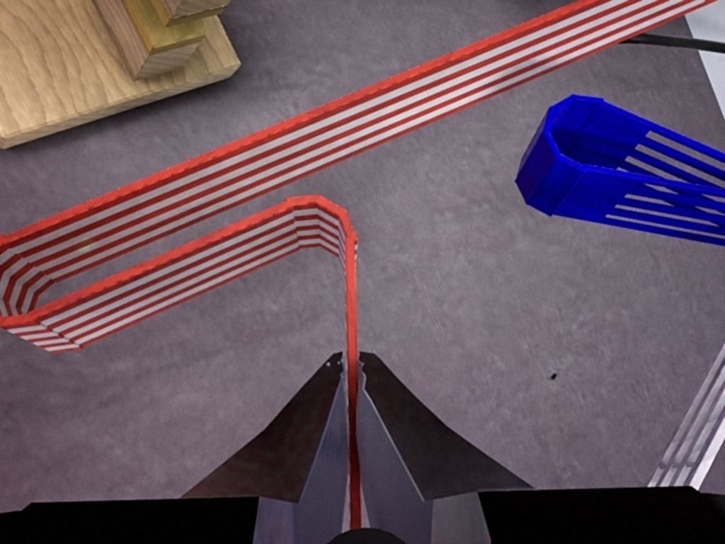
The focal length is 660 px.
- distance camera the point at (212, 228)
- 28.1 centimetres or so.
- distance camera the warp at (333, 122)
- 15.5 centimetres or so.
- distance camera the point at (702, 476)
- 12.9 centimetres or so.
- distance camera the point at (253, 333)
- 28.4 centimetres or so.
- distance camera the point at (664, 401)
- 42.6 centimetres or so.
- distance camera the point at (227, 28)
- 30.0 centimetres or so.
